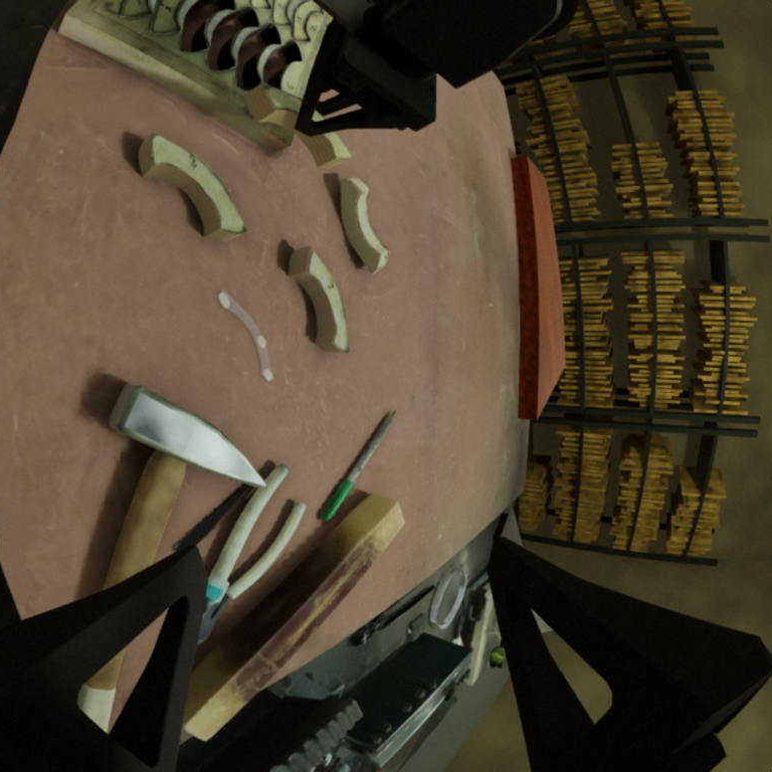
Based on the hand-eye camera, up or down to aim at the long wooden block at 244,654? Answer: down
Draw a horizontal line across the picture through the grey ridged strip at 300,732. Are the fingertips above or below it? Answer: above
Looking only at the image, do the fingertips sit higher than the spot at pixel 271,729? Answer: yes
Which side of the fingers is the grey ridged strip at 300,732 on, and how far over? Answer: left: 2.1 inches
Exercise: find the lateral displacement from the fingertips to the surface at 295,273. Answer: left: 1.7 inches
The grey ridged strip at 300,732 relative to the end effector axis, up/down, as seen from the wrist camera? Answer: down: 13.5 inches
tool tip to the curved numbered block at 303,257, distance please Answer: 9.9 inches
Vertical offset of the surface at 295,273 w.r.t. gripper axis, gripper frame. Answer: up: 2.7 inches
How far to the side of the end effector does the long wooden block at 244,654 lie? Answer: left: 3.2 inches
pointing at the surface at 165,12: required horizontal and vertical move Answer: left: 5.2 inches, up: 11.1 inches
